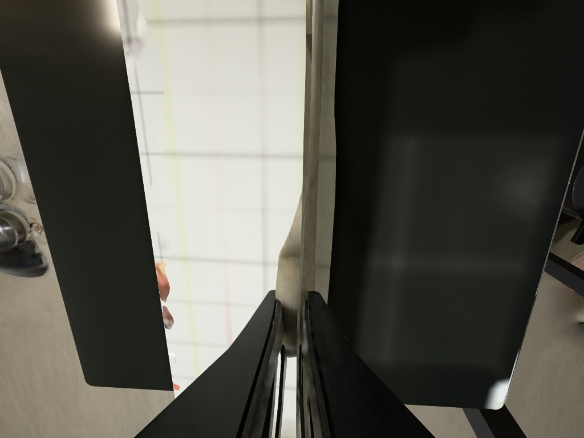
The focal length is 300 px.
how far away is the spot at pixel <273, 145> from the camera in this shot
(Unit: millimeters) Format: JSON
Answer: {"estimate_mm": 214}
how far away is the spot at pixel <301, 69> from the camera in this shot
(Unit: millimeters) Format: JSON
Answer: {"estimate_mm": 197}
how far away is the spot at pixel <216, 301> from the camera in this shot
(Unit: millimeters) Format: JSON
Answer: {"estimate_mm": 259}
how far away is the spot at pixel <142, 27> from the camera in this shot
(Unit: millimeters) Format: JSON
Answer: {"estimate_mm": 199}
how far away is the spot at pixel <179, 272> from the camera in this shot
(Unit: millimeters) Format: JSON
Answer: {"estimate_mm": 253}
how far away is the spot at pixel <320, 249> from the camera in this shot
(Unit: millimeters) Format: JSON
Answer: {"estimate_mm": 234}
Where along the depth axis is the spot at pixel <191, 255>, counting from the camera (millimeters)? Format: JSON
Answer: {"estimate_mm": 248}
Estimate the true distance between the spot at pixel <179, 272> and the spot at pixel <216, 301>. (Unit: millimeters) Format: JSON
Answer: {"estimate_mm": 40}
